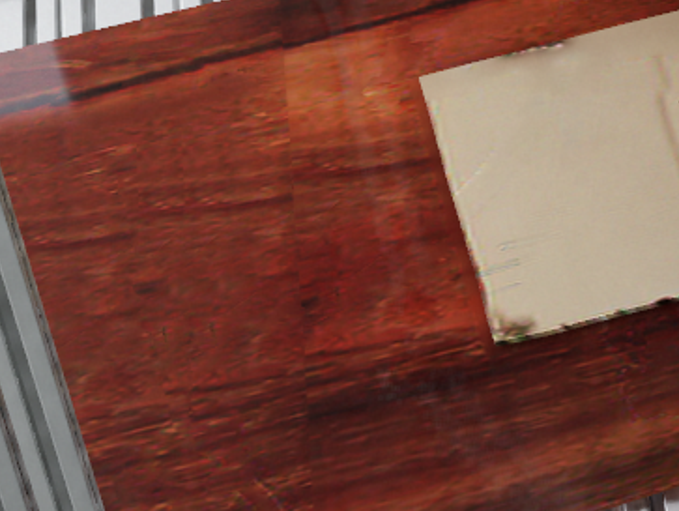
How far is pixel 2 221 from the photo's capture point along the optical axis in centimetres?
261.0

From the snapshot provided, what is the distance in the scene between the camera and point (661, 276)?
324.6 centimetres

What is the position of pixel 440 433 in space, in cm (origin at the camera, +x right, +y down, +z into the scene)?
(6.0, 10.5, 317.9)

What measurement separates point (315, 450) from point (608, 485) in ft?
0.630

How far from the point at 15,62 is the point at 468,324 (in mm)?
465

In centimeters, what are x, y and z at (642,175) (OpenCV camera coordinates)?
(18.8, -5.0, 332.9)

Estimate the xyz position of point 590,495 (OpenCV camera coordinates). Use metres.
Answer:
(0.145, 0.138, 3.101)

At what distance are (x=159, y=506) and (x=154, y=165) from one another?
34.0cm

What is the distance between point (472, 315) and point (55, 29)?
1.542 ft

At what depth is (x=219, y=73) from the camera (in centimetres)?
351.6

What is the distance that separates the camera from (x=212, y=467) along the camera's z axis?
3198 millimetres

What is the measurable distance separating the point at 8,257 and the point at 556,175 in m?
0.784

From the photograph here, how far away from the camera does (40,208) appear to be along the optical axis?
3.438m

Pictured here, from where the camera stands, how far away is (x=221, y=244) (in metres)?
3.369

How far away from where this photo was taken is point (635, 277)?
3.250m

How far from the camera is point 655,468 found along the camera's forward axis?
3.103 m

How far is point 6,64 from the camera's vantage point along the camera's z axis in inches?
140.70
